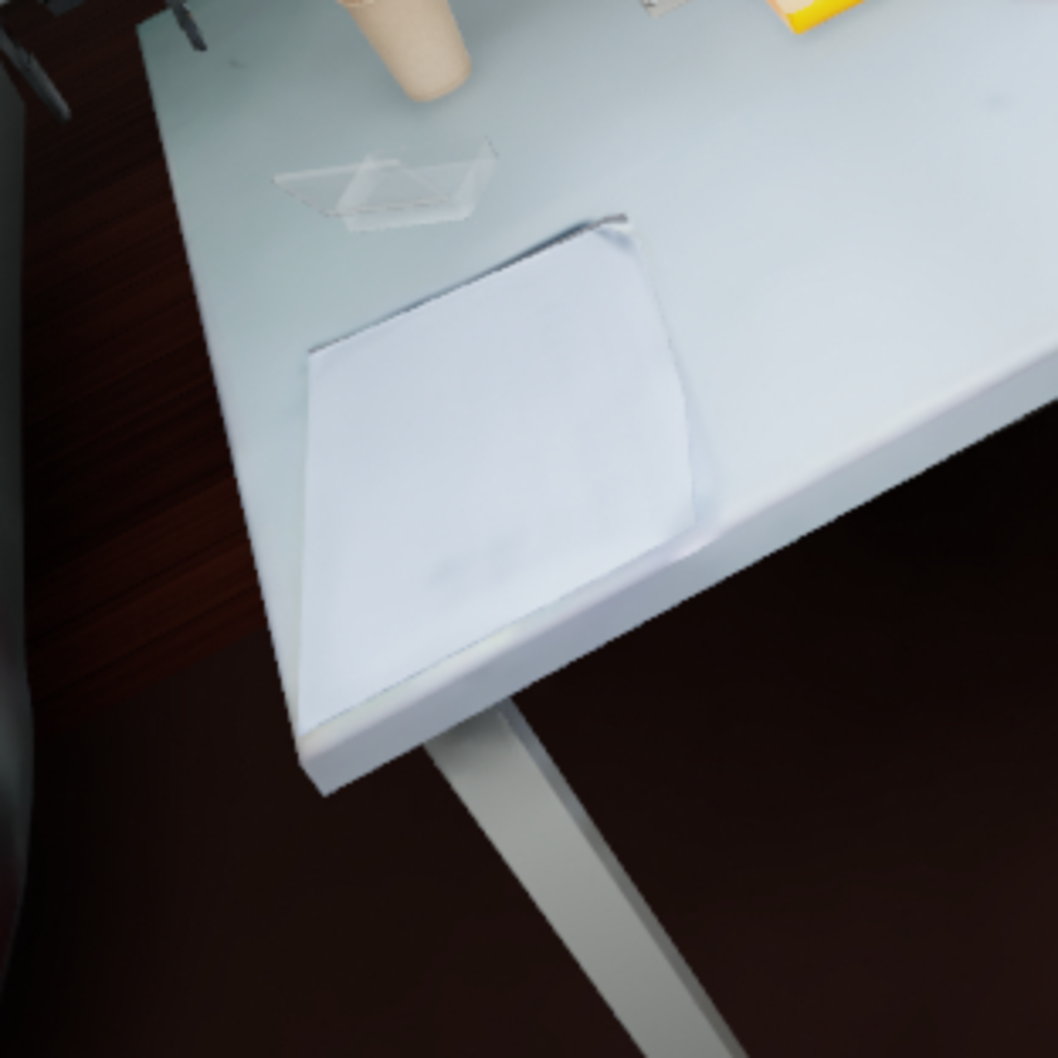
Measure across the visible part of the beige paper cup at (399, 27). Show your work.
Real size ≈ 6.3 cm
Endpoints: (366, 40), (450, 8)
Size in pixels = sqrt((450 - 366)^2 + (40 - 8)^2) = 90 px
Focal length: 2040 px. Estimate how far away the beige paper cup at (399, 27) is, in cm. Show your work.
Depth = focal length * real size / size in pixels = 2040 * 6.3 / 90 = 142.8 cm
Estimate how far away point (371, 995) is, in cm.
181.3
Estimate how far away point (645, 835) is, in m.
1.837
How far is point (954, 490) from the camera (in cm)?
202.7
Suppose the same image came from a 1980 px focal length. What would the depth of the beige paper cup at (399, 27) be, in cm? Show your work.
Depth = focal length * real size / size in pixels = 1980 * 6.3 / 90 = 138.6 cm
